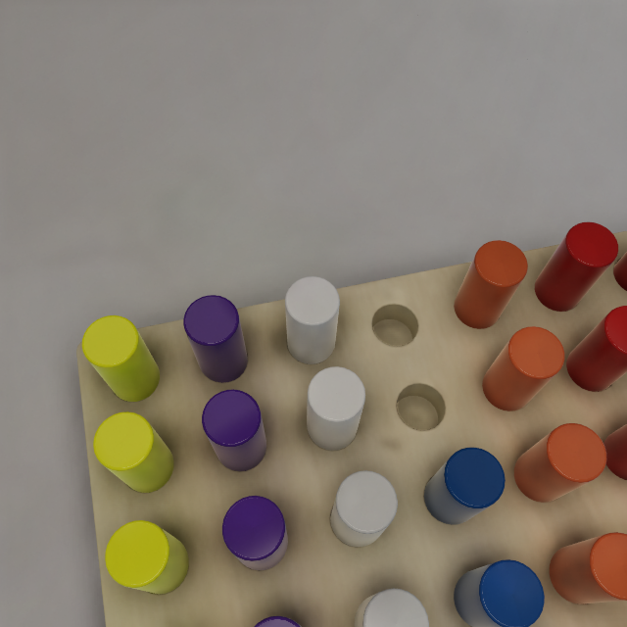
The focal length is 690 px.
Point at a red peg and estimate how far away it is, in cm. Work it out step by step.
Location: (575, 250)
Edges: (554, 252), (596, 281)
Span in the image = sqrt((596 - 554)^2 + (281 - 252)^2) = 51 px
True span ≈ 1.4 cm
Depth = focal length * true span / span in the image = 690 * 1.4 / 51 = 18.9 cm
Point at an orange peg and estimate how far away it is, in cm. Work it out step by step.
Location: (570, 451)
Edges: (546, 436), (573, 490)
Span in the image = sqrt((573 - 546)^2 + (490 - 436)^2) = 60 px
True span ≈ 1.5 cm
Depth = focal length * true span / span in the image = 690 * 1.5 / 60 = 17.2 cm
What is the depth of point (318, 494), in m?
0.188
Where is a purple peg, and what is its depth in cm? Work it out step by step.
Location: (232, 420)
Edges: (210, 443), (261, 417)
Span in the image = sqrt((261 - 210)^2 + (443 - 417)^2) = 57 px
True span ≈ 1.4 cm
Depth = focal length * true span / span in the image = 690 * 1.4 / 57 = 16.9 cm
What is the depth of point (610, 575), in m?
0.154
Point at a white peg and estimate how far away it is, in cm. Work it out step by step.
Location: (308, 341)
Edges: (286, 320), (337, 320)
Span in the image = 337 - 286 = 51 px
True span ≈ 1.4 cm
Depth = focal length * true span / span in the image = 690 * 1.4 / 51 = 18.9 cm
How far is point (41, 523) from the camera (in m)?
0.199
